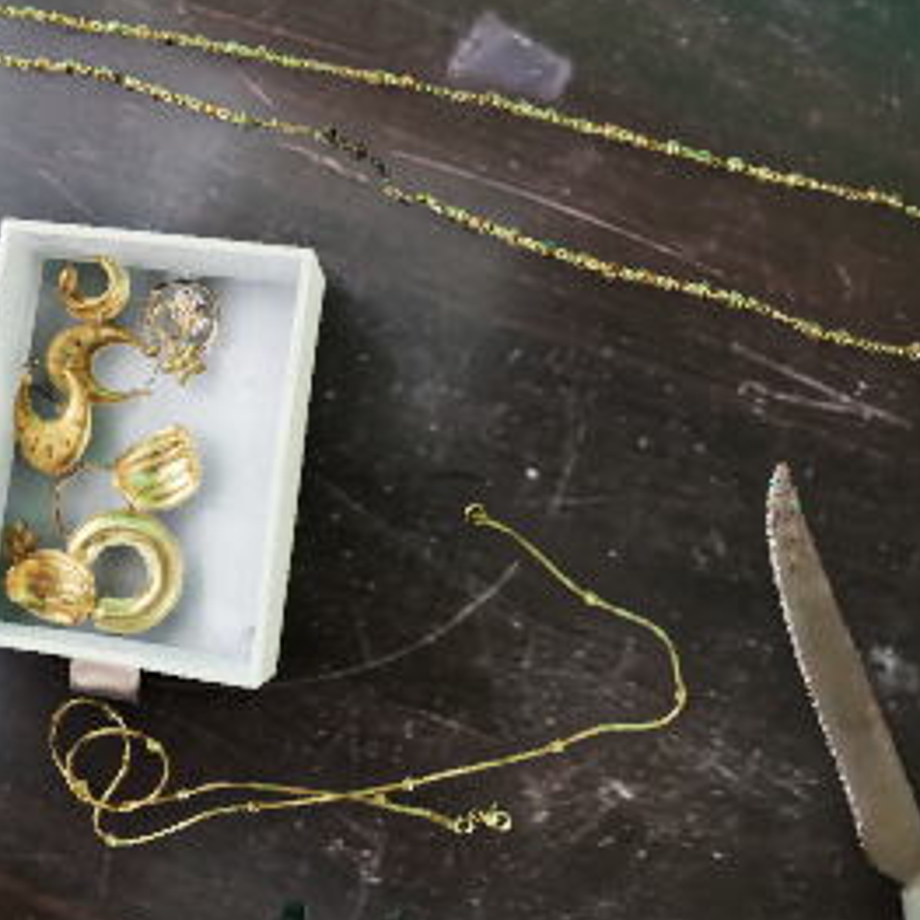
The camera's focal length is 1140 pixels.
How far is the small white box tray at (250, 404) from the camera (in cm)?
22.8
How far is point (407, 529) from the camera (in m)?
0.23
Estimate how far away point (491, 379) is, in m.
0.24
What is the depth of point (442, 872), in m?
0.22
